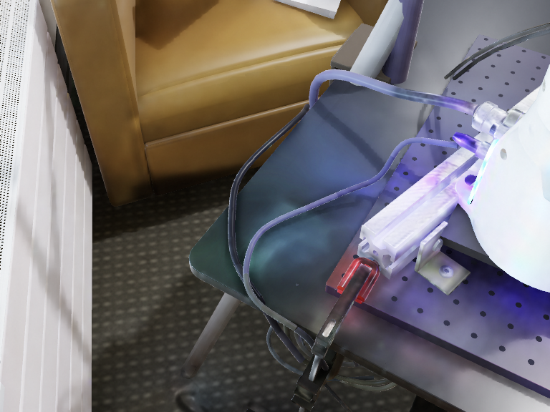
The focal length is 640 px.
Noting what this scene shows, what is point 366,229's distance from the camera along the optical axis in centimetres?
58.6

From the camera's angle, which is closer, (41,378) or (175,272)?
(41,378)

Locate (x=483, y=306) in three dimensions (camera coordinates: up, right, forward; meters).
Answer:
(-0.092, 0.190, 0.587)

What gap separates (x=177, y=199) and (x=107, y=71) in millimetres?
529

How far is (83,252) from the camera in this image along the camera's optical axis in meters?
1.250

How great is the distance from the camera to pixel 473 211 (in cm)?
59.2

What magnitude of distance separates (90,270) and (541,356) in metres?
0.949

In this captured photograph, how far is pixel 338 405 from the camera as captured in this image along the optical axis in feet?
4.275

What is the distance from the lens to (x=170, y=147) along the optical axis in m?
1.381

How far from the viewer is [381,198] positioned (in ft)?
2.198

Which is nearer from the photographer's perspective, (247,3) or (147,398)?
(147,398)

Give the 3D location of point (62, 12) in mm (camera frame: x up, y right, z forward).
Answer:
(321, -352, 1064)

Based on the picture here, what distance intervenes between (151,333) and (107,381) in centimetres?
13.6

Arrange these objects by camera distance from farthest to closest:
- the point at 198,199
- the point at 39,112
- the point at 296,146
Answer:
1. the point at 198,199
2. the point at 39,112
3. the point at 296,146

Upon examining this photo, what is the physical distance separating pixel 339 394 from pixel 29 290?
0.712 metres

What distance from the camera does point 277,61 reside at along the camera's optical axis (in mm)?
1363

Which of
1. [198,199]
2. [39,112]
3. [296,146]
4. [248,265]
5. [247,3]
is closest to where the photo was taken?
[248,265]

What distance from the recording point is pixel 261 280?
618mm

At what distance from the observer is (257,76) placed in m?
1.355

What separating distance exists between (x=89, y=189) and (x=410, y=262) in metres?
0.954

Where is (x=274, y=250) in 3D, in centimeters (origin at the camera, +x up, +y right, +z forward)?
(-4.5, 0.0, 64.0)

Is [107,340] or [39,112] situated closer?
[39,112]

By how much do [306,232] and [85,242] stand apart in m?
0.746
